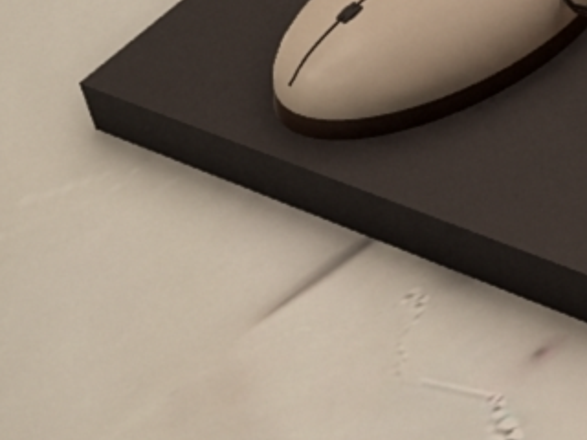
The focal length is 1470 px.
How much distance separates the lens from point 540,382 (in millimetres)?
340

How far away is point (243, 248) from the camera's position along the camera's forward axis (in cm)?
39.2

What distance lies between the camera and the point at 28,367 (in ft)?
1.230

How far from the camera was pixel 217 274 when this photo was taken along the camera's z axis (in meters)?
0.387

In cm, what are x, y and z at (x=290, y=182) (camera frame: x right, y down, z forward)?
(-0.1, -1.0, 39.3)

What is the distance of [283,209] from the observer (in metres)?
0.400

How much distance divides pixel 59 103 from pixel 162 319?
0.341 ft

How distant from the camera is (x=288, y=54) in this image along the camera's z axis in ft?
1.296

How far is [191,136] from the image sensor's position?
41.0 centimetres

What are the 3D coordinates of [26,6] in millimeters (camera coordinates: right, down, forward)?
(-88, -71, 498)

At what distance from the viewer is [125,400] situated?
361 millimetres

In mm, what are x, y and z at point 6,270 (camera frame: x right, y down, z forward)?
(-76, 13, 403)

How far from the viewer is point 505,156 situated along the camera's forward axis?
0.373m
